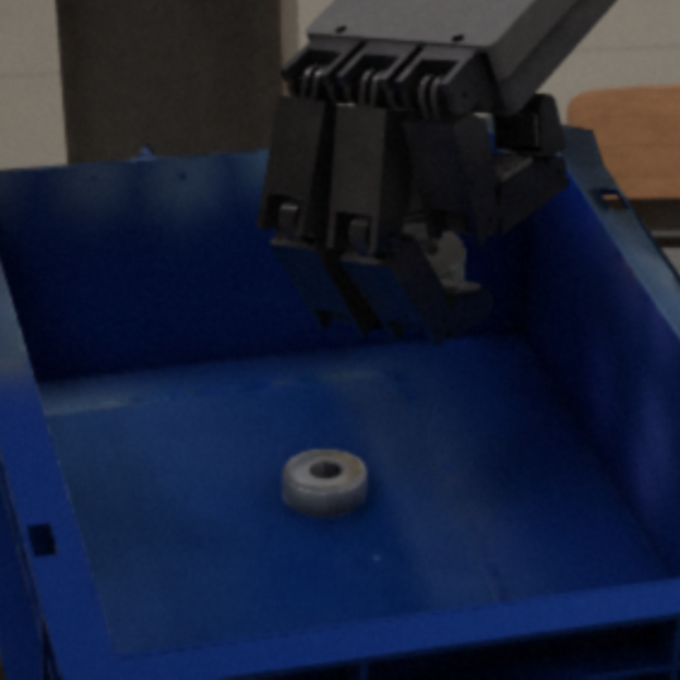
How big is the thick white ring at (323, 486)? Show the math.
Physical span ~ 3.8 cm
Opposite edges: (281, 482), (367, 482)
Span in the image = 367 - 281 = 86 px
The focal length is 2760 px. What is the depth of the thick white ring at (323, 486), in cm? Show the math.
Depth = focal length * physical span / span in the image = 2760 * 3.8 / 86 = 122.0 cm
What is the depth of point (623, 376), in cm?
123.3
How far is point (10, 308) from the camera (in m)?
1.138
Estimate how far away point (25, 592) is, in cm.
114.0
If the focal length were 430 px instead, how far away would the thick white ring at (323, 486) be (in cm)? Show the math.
Depth = focal length * physical span / span in the image = 430 * 3.8 / 86 = 19.0 cm
